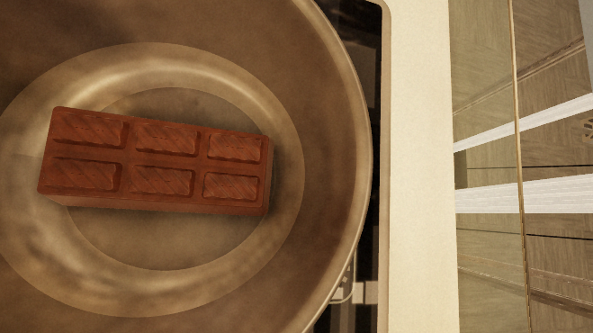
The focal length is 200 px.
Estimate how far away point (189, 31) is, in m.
0.075
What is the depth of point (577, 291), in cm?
108.8
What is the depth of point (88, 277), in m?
0.069
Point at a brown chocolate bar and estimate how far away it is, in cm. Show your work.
Pixel: (98, 150)
Endpoints: (150, 210), (163, 120)
Span in pixels = √((163 − 150)² + (210 − 120)²) = 91 px
Real span ≈ 3.2 cm
Distance = focal length × real span ÷ span in pixels = 200 × 3.2 ÷ 91 = 7.0 cm
